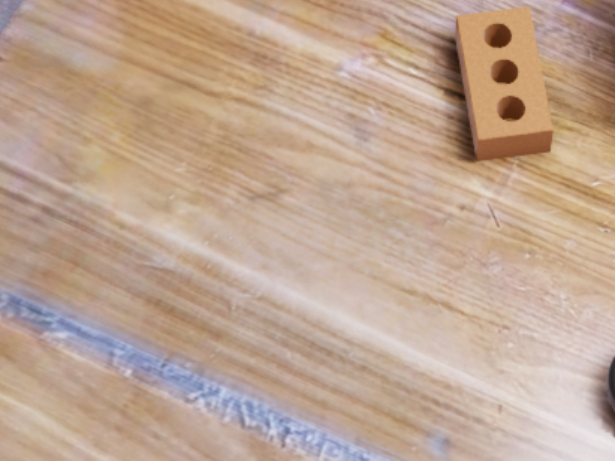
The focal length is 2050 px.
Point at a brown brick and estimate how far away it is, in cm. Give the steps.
Position in the image: (505, 72)
Edge pixels: (491, 10), (516, 155)
Size in pixels = sqrt((516 - 491)^2 + (155 - 10)^2) = 147 px
Actual size ≈ 10.4 cm
Distance from the camera = focal length * actual size / size in pixels = 2050 * 10.4 / 147 = 145.0 cm
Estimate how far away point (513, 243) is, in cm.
139.1
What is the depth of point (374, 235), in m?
1.391
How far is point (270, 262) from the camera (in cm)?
137.9
